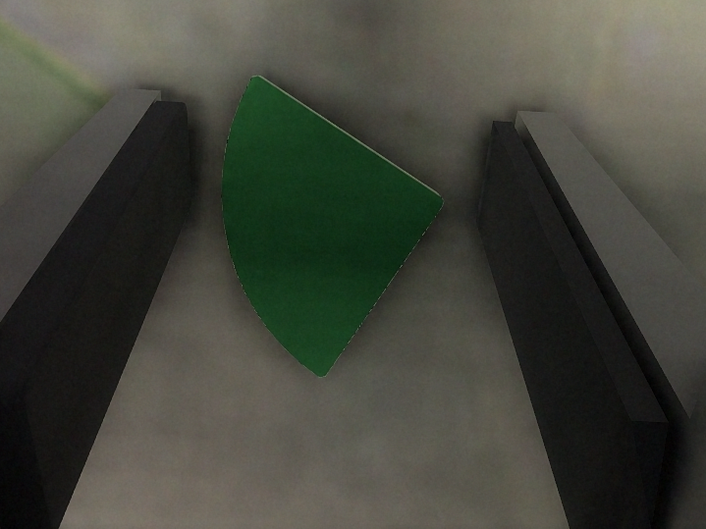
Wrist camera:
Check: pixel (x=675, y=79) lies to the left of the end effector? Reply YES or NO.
NO
